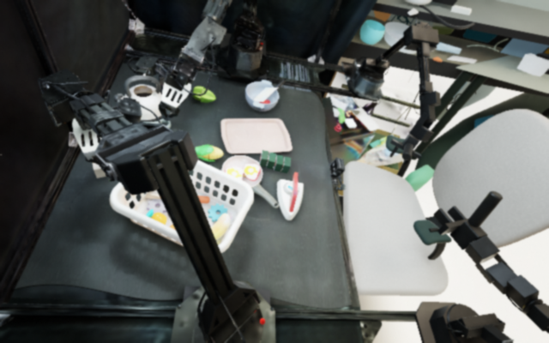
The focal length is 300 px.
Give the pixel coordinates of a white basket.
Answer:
(229,180)

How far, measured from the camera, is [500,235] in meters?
1.04

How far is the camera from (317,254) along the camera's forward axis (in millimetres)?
784

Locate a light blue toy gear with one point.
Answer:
(213, 216)

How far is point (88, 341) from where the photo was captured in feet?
1.87

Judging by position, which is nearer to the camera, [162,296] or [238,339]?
[238,339]

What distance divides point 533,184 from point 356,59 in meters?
0.80

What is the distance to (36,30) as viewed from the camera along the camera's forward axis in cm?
56.8

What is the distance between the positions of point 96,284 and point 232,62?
0.83 m

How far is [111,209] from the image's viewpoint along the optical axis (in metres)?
0.73

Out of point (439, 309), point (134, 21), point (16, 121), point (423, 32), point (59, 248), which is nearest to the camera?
point (16, 121)

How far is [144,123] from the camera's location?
44.1 centimetres

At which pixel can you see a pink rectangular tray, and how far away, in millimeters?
(252,132), 992 millimeters

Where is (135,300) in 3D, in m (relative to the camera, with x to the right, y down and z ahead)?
(-0.291, 0.269, 0.627)

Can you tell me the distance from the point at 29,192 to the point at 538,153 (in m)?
1.43

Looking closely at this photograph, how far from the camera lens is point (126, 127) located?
0.43 metres

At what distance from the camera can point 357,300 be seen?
2.410ft

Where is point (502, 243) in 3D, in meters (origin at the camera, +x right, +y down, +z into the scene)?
(0.782, 0.246, 1.032)

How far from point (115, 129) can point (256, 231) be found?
449mm

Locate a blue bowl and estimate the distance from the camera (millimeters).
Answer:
(250,90), 1077 millimeters

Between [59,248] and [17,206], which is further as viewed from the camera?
[59,248]
